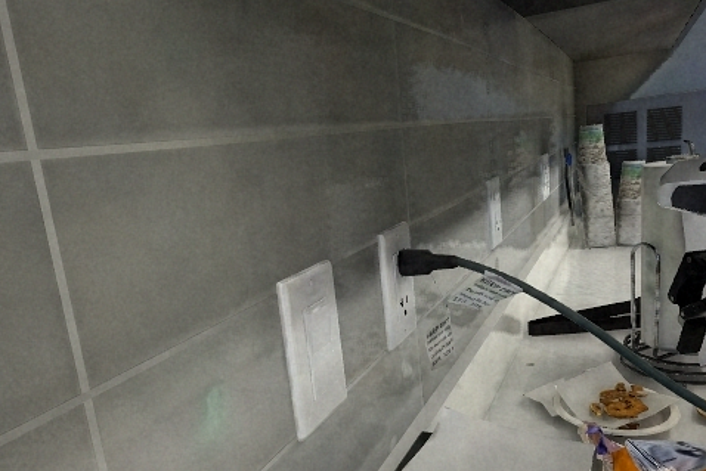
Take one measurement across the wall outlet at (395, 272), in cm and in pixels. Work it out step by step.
Actual span ≈ 11.2 cm
Edge pixels: (392, 227), (401, 340)
Span in pixels = sqrt((401 - 392)^2 + (340 - 227)^2) = 113 px
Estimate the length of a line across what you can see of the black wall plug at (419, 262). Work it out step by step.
Actual span ≈ 5.5 cm
Edge pixels: (397, 262), (457, 262)
Span in pixels = 457 - 397 = 60 px
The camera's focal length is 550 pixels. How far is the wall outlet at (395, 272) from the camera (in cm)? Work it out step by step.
Distance from the camera = focal length * actual span / span in pixels = 550 * 11.2 / 113 = 54.5 cm
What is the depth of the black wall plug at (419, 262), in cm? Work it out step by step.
Distance from the camera = focal length * actual span / span in pixels = 550 * 5.5 / 60 = 50.4 cm
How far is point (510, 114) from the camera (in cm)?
104.4
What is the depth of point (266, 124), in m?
0.356
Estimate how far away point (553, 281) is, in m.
1.409
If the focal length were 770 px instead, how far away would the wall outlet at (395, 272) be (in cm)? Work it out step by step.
Distance from the camera = focal length * actual span / span in pixels = 770 * 11.2 / 113 = 76.3 cm
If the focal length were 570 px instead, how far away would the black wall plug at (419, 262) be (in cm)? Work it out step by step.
Distance from the camera = focal length * actual span / span in pixels = 570 * 5.5 / 60 = 52.2 cm
